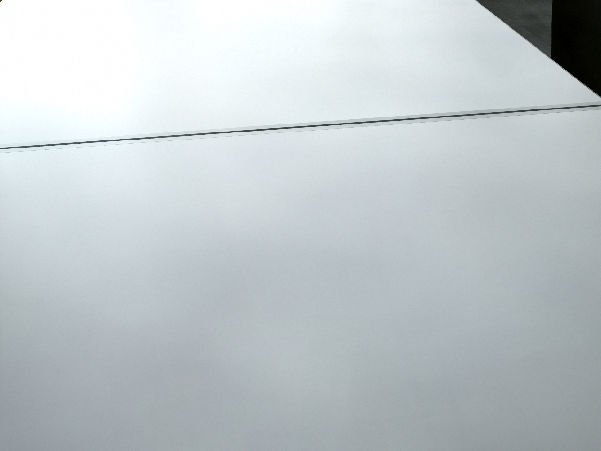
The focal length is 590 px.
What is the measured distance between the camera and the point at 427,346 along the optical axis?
344 millimetres

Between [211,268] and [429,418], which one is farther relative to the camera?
[211,268]

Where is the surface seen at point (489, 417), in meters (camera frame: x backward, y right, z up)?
(-0.304, 0.098, -0.099)

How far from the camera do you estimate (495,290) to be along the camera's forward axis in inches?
15.05

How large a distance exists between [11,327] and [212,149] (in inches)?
9.63

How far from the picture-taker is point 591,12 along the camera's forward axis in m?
1.099

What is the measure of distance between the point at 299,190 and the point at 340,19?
46.6 centimetres

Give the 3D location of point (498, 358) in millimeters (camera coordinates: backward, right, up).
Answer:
(-336, 113, -76)

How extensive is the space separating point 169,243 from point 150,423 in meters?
0.155

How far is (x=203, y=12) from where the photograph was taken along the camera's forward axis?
2.950ft

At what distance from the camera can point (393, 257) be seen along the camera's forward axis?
0.412 m

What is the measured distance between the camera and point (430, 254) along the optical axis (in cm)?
41.3

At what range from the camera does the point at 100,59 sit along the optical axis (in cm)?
74.4

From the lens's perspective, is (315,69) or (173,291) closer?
(173,291)

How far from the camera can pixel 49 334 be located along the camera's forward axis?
35.9 cm

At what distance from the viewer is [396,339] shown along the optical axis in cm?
34.9

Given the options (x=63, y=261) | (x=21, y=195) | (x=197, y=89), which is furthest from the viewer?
(x=197, y=89)

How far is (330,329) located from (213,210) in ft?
0.512

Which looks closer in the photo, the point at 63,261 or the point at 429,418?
the point at 429,418

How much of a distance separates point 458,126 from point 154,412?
0.398 metres

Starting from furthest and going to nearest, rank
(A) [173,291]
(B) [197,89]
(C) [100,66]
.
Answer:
(C) [100,66], (B) [197,89], (A) [173,291]

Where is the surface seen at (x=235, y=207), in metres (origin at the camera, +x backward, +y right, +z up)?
(-0.466, -0.052, 0.014)

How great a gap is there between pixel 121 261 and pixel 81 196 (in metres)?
0.102
